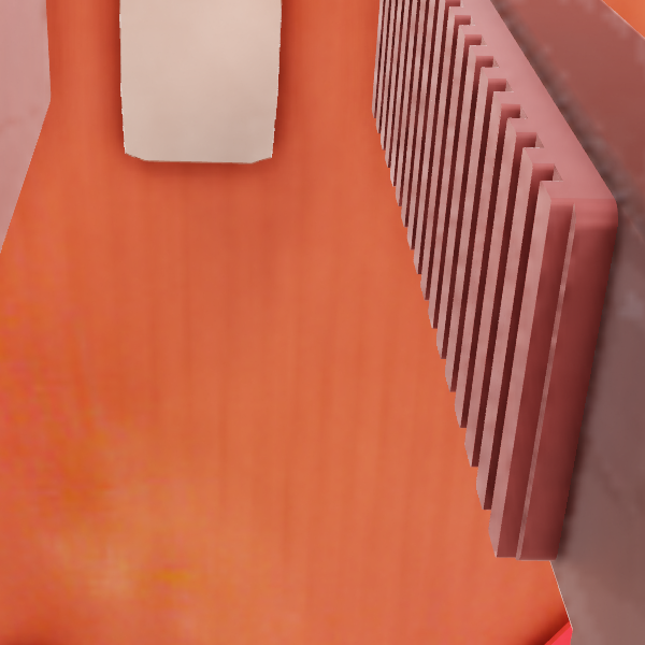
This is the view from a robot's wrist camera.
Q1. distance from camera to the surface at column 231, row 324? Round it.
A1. 7 in

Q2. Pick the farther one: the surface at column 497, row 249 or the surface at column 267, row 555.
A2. the surface at column 267, row 555

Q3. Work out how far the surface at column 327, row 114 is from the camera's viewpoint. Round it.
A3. 6 in

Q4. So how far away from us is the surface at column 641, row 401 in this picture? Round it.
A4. 2 in

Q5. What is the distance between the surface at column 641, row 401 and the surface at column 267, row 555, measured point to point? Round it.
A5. 5 in

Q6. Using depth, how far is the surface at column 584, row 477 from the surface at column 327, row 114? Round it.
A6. 4 in

